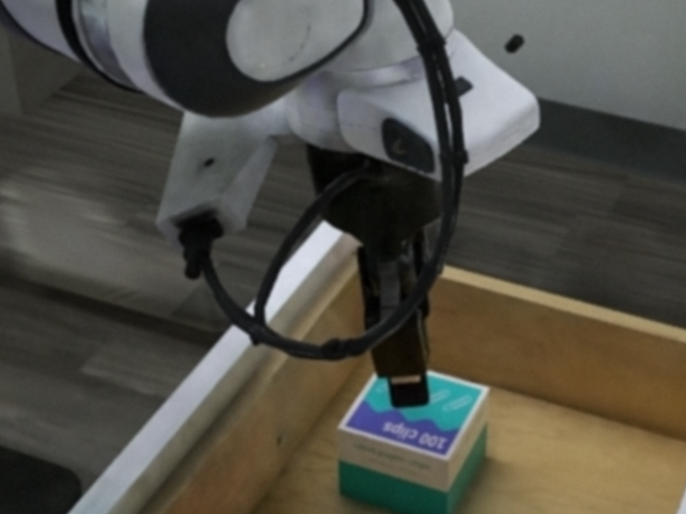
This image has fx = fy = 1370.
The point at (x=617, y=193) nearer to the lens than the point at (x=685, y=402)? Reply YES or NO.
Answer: NO.
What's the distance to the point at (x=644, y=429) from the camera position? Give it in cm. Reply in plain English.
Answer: It's 90.7 cm away.
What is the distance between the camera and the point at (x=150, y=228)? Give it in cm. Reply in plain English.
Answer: Its depth is about 235.6 cm.
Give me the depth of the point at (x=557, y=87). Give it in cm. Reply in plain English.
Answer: It's roughly 244.6 cm from the lens.
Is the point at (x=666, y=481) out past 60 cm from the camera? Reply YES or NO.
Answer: YES.
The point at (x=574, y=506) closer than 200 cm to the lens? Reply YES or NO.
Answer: YES.
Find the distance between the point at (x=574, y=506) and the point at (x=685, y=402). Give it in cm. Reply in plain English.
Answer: Estimated: 10.1 cm.
